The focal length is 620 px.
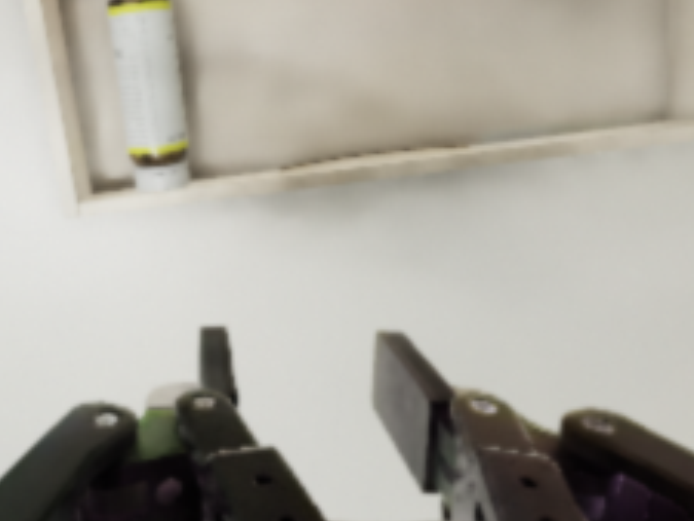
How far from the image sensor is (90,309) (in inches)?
10.21

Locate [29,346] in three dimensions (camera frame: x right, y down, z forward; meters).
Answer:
(-0.143, 0.039, 0.257)

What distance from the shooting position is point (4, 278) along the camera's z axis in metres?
0.24

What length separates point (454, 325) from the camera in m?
0.31

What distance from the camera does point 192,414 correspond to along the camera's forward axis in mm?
116

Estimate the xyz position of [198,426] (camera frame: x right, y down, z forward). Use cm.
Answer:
(-2.8, 2.9, 11.2)

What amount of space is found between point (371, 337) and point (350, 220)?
0.06m

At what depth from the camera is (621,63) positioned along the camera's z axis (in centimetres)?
28.5

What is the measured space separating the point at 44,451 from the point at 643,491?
10.8 cm

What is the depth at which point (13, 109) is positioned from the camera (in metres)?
0.22

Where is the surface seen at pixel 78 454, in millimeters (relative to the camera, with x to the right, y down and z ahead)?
(-45, 32, 100)

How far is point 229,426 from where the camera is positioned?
0.11 metres

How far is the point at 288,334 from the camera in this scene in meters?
0.29

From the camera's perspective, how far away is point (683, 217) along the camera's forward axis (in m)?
0.32
